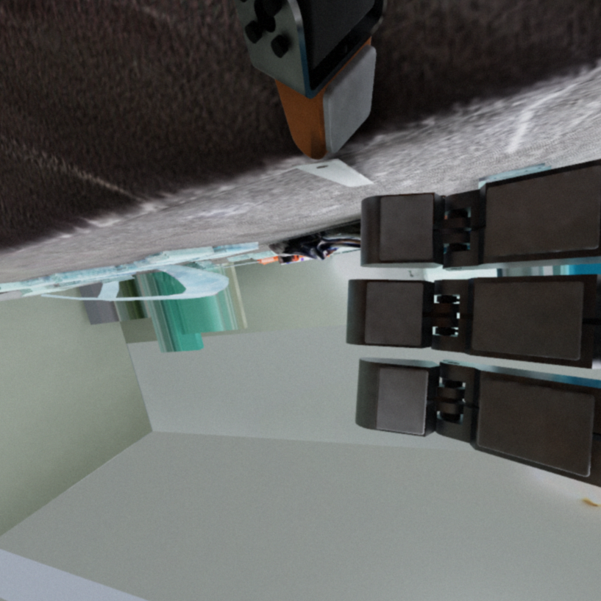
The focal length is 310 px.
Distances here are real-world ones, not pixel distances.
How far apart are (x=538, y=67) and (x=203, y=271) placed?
0.590m

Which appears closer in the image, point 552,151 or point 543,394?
point 543,394

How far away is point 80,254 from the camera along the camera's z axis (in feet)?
1.043

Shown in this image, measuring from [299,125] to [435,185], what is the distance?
0.202m

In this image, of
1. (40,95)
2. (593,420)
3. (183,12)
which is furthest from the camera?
(40,95)

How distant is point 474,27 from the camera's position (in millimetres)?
105

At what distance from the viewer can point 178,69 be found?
0.152m

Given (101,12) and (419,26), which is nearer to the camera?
(419,26)

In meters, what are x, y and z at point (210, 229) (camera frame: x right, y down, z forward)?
(-0.083, -0.065, 0.299)

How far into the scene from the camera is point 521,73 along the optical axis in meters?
0.103

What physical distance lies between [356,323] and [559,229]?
7.8cm

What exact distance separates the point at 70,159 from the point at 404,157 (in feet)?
0.625

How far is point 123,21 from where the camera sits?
0.522ft

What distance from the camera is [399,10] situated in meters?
0.112

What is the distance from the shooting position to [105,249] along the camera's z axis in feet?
1.007

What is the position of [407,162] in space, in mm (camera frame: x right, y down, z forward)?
(60, -76, 173)

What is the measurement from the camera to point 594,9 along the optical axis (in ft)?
0.303
